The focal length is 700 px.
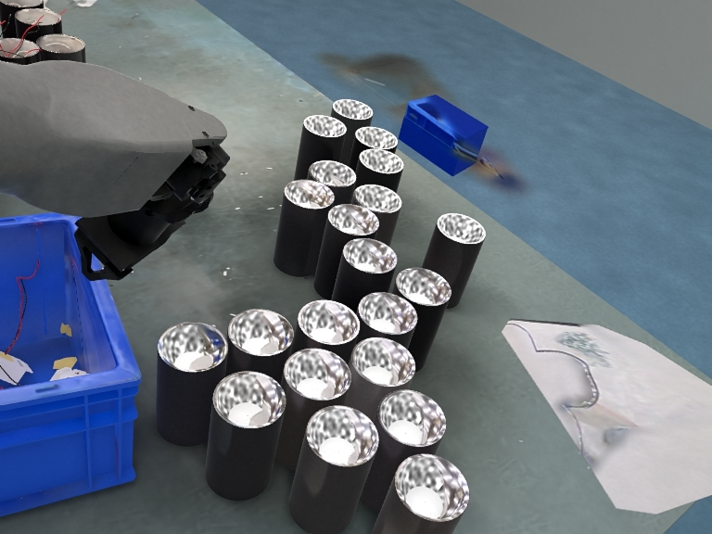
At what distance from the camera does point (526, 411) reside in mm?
1142

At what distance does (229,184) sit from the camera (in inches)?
58.01

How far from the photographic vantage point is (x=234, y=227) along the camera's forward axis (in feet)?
4.471

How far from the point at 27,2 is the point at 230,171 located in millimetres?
673

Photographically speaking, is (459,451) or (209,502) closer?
(209,502)

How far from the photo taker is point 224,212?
54.86 inches

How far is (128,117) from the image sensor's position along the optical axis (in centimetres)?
54.0

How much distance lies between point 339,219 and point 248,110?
64.3 centimetres

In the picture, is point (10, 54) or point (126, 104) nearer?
point (126, 104)

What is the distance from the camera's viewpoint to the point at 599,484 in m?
1.057

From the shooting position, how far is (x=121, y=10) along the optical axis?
6.712 ft

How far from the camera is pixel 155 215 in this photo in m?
0.670

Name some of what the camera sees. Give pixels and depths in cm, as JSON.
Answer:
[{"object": "white driver", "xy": [19, 369], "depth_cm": 96.9}, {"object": "finished lamp", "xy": [332, 475], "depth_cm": 81.7}]

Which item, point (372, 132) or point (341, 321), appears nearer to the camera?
point (341, 321)

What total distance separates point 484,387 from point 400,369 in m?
0.250

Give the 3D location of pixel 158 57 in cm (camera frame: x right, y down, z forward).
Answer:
(-52.7, -56.1, 186.3)

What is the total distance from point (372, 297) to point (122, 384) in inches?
16.06

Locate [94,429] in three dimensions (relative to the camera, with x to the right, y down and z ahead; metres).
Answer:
(-0.312, 0.194, 0.829)
